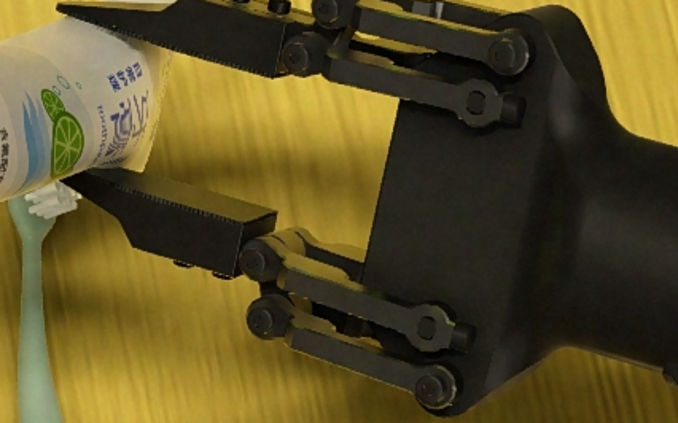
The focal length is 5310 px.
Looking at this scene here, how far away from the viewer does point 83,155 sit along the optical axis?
1.175 m

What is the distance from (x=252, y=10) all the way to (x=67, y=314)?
141 millimetres

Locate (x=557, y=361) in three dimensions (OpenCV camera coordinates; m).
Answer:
(0.054, 0.037, 1.316)

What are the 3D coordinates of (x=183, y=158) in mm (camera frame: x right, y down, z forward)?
(-39, -13, 1327)

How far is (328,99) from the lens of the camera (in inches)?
52.63

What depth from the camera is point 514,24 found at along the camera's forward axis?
1.167m

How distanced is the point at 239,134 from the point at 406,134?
0.512ft

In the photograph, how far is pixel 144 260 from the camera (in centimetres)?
131.5

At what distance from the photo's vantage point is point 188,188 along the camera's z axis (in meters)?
1.222

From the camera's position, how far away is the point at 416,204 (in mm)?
1181

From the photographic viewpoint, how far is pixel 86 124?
46.25 inches

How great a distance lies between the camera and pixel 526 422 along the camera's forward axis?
4.294 feet

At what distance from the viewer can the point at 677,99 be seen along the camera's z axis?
1346 millimetres

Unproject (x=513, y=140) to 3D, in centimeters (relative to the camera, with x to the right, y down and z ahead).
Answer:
(3.8, -1.6, 117.1)
